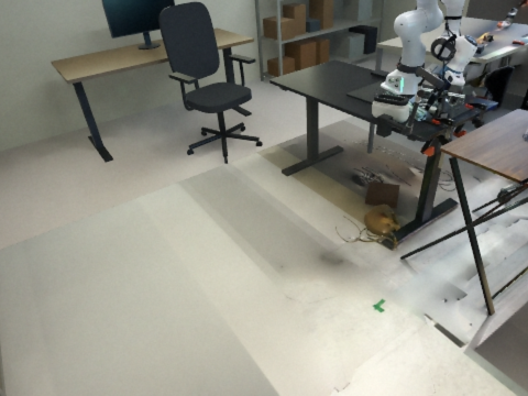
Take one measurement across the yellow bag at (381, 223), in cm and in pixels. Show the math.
True size ≈ 21.0 cm
Edges: (364, 220), (399, 228)
Apparent size = √((399 - 364)² + (228 - 220)²) = 36 px
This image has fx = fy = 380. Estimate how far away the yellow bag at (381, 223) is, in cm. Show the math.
Depth = focal length × true size / apparent size = 380 × 21.0 / 36 = 221.7 cm
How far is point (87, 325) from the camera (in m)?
1.863
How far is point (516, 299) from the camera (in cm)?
182.2
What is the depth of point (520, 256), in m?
2.045
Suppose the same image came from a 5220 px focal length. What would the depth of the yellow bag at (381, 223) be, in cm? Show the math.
Depth = focal length × true size / apparent size = 5220 × 21.0 / 36 = 3045.0 cm
